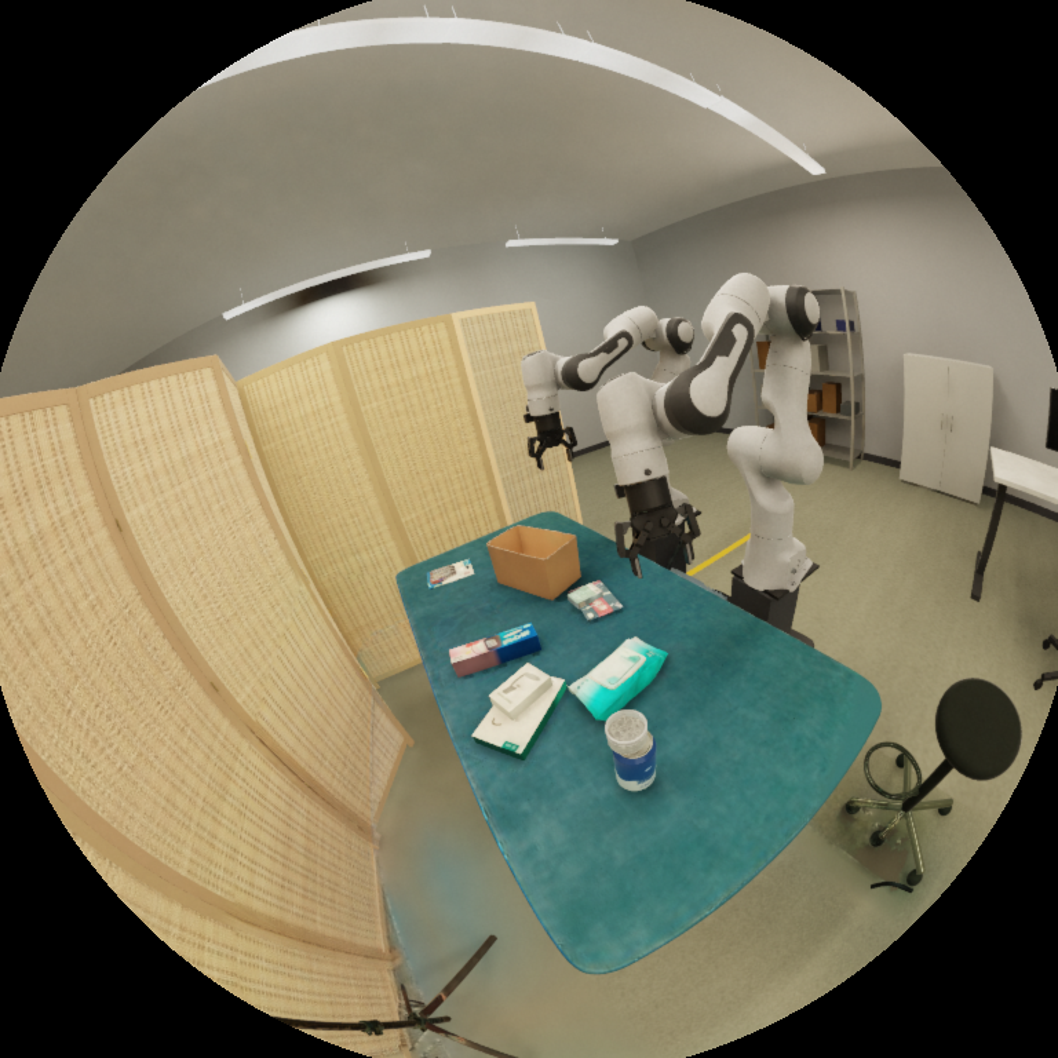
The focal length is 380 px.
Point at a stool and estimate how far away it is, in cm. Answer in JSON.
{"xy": [850, 807], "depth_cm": 67.1}
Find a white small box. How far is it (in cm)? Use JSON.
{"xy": [513, 689], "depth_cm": 69.0}
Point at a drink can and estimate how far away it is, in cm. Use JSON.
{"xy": [637, 768], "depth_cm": 44.5}
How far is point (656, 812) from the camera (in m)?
0.443
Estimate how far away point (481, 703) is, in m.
0.740
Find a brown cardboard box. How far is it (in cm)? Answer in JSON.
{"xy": [551, 559], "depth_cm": 96.9}
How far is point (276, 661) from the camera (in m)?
0.894
